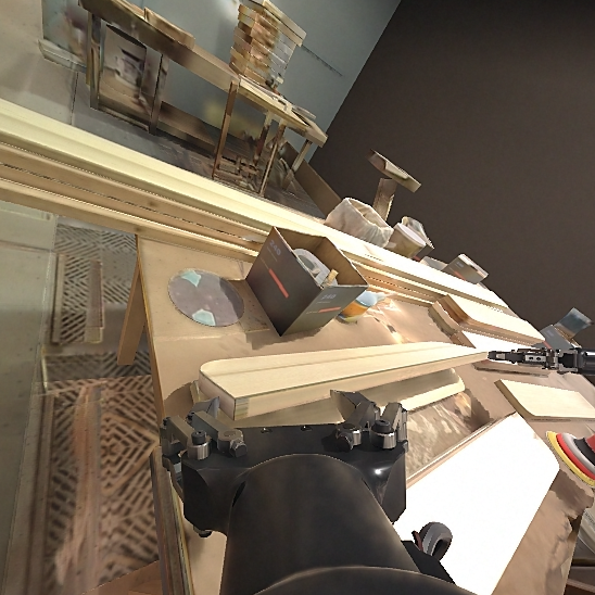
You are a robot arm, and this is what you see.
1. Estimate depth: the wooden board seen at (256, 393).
20.5cm.
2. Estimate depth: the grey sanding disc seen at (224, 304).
39.9cm.
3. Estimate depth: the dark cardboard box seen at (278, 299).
42.1cm.
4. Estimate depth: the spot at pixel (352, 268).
47.8cm.
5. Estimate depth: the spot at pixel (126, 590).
53.5cm.
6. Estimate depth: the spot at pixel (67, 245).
115.8cm.
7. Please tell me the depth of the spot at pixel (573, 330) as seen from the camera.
128.2cm.
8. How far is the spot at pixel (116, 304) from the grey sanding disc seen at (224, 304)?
100.1cm.
